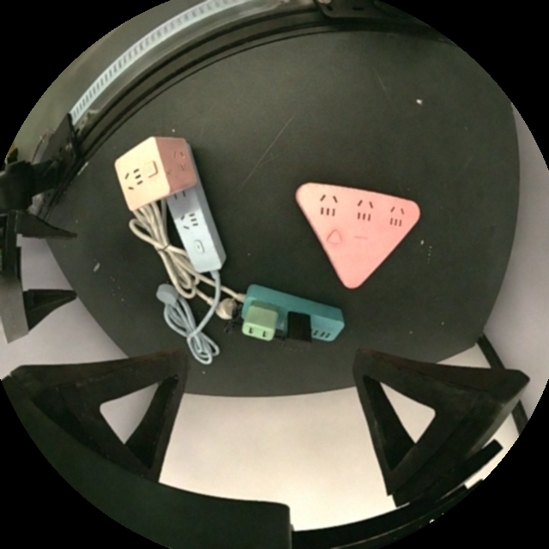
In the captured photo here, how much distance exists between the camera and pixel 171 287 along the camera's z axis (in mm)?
294

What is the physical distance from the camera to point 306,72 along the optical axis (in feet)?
0.477

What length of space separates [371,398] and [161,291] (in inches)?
12.13

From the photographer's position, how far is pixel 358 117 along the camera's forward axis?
0.557ft

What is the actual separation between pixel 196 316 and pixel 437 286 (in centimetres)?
45.3

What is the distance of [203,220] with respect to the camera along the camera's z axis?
228 millimetres

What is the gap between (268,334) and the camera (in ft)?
0.822

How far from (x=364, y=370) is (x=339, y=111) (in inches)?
9.78

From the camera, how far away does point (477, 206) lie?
0.192 metres

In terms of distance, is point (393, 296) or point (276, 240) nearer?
point (276, 240)

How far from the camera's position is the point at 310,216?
208 mm

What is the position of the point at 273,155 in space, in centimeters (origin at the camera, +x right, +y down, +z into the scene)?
(-0.2, -13.8, 20.7)

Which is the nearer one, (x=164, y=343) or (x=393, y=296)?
(x=393, y=296)

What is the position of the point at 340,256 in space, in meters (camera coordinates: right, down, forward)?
(0.075, -0.021, 0.221)

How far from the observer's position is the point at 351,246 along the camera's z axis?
0.216m

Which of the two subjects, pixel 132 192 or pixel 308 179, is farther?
pixel 308 179

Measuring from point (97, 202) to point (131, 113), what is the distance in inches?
6.65
